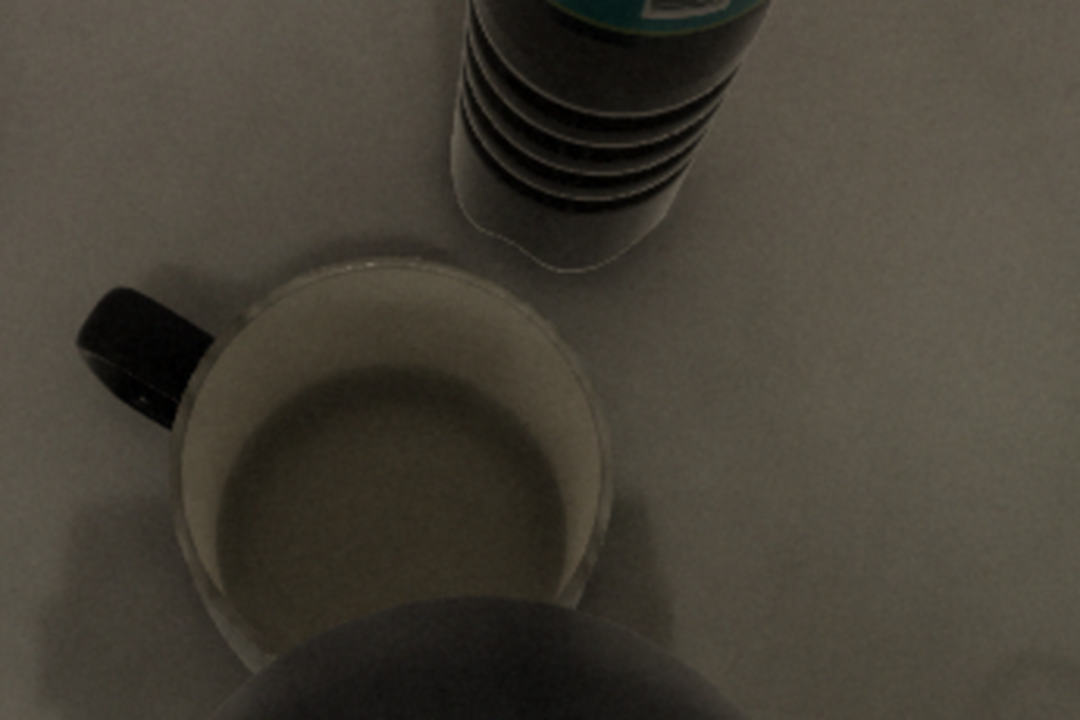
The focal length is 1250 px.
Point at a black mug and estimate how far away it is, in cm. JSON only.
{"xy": [471, 396], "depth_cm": 31.9}
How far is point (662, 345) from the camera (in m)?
0.335
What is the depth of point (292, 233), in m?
0.338
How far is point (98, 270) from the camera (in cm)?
33.3
